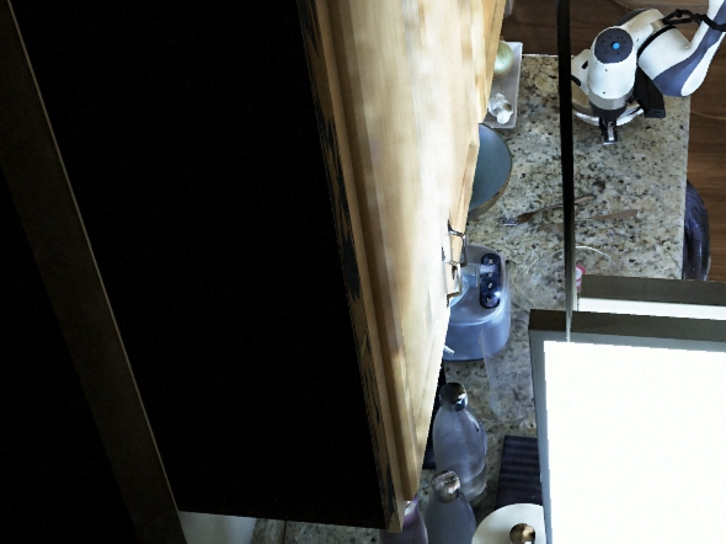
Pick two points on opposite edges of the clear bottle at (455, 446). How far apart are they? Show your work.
True size ~ 8.2 cm
Edge pixels: (433, 448), (483, 444)
Apparent size = sqrt((483 - 433)**2 + (448 - 444)**2) = 50 px
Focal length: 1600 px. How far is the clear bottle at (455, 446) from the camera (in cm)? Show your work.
Depth = focal length * true size / apparent size = 1600 * 8.2 / 50 = 262.4 cm
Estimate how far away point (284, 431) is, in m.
2.021
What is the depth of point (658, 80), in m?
2.908
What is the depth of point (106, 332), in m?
1.893
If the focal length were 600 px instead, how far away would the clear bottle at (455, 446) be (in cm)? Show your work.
Depth = focal length * true size / apparent size = 600 * 8.2 / 50 = 98.4 cm
